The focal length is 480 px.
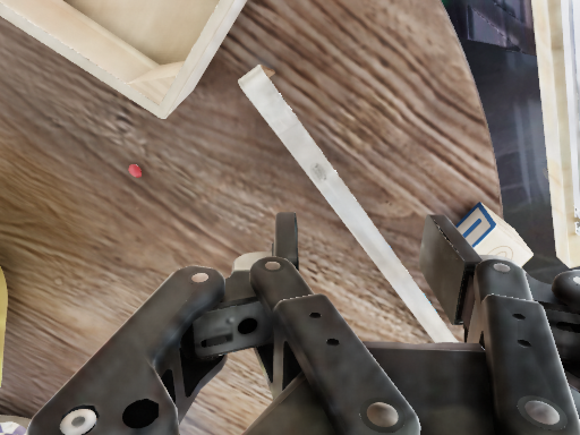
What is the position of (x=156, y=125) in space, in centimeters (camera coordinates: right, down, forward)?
(-7.3, -5.0, 26.0)

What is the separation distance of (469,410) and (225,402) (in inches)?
11.44

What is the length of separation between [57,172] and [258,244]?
0.122 metres

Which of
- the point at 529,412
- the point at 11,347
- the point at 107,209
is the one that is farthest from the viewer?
the point at 11,347

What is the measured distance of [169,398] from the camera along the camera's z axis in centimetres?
8.3

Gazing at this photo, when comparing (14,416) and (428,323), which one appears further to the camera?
(14,416)

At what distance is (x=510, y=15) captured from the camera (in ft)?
1.851

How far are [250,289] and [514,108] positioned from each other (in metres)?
1.346

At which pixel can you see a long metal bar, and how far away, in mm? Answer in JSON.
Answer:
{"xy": [296, 135], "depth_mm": 223}

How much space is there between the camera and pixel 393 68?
24.9cm

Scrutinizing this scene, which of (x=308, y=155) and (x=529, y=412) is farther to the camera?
(x=308, y=155)

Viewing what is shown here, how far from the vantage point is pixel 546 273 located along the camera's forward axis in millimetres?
1501

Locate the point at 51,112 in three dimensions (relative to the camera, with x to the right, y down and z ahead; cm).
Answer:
(-12.9, -5.6, 25.7)

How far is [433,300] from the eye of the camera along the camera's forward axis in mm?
309

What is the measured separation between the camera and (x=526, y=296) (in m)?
0.113

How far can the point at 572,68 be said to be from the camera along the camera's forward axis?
1.558ft

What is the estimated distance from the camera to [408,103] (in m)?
0.257

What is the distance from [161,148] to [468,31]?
625mm
